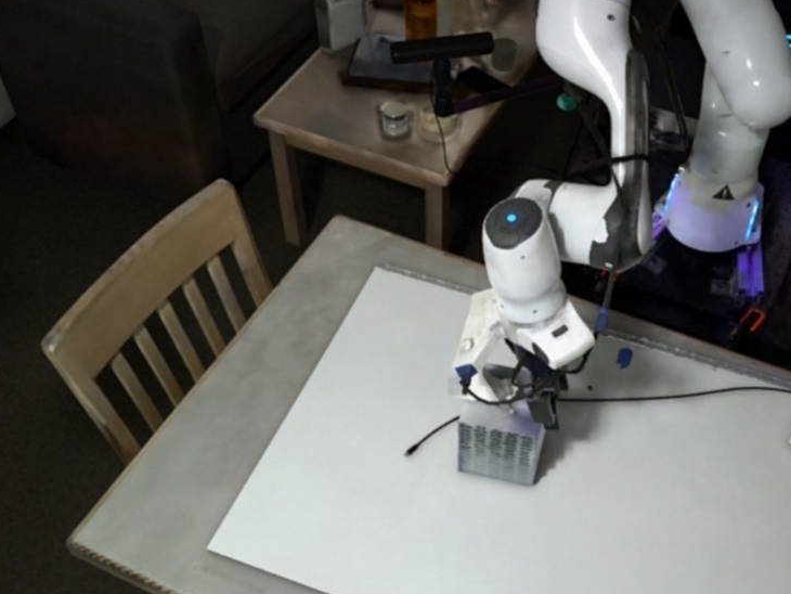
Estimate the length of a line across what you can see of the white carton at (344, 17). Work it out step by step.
Physical size ≈ 14.2 cm
Edge pixels: (316, 20), (366, 15)
Size in the image = √((366 - 316)² + (20 - 15)²) = 50 px
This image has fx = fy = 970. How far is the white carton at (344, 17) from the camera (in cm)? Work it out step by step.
Depth = focal length × physical size / size in the image = 970 × 14.2 / 50 = 275.5 cm
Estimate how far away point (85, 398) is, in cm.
147.8
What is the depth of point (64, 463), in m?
2.342
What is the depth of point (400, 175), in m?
2.427
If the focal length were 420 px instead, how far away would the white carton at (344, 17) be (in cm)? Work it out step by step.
Depth = focal length × physical size / size in the image = 420 × 14.2 / 50 = 119.3 cm
